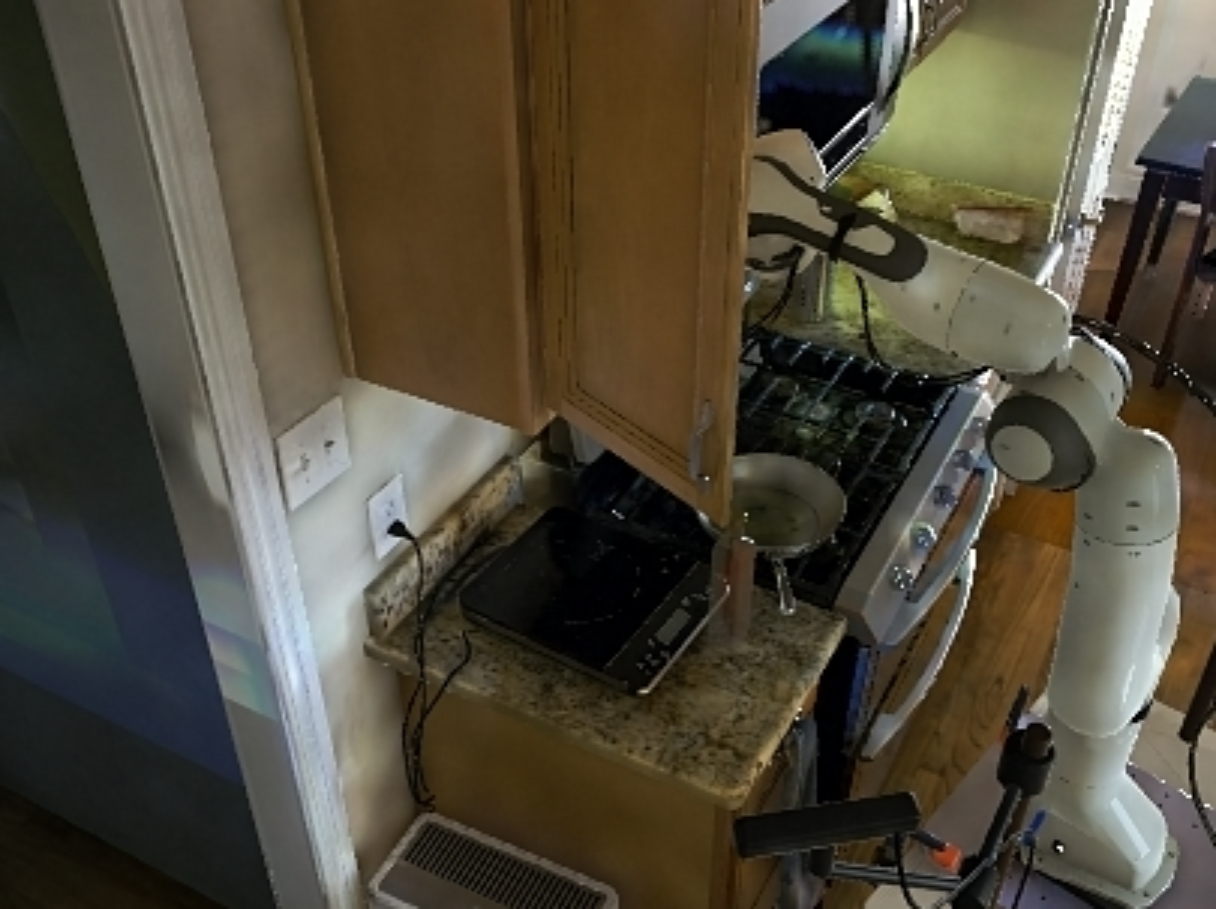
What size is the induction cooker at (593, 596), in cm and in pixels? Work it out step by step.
Physical span ≈ 35.5 cm
Opposite edges: (501, 553), (690, 641)
Span in the image = √((690 - 501)² + (641 - 553)²) = 208 px
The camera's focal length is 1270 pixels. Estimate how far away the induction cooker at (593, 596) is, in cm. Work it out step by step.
Depth = focal length × physical span / span in the image = 1270 × 35.5 / 208 = 216.8 cm
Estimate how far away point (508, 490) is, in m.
2.270
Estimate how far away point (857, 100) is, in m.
2.155
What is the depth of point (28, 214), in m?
1.688
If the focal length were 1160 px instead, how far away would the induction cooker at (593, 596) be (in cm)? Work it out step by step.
Depth = focal length × physical span / span in the image = 1160 × 35.5 / 208 = 198.0 cm
